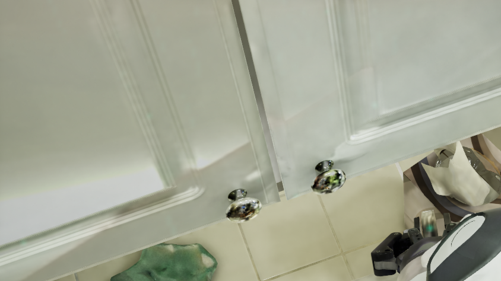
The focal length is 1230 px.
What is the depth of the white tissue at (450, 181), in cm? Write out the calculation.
Actual span ≈ 5.0 cm
Edges: (435, 191), (472, 167)
Span in the image = √((472 − 435)² + (191 − 167)²) = 44 px
Distance = focal length × actual span / span in the image = 1230 × 5.0 / 44 = 139.8 cm
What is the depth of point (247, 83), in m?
0.92
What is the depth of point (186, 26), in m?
0.83
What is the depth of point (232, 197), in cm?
102.9
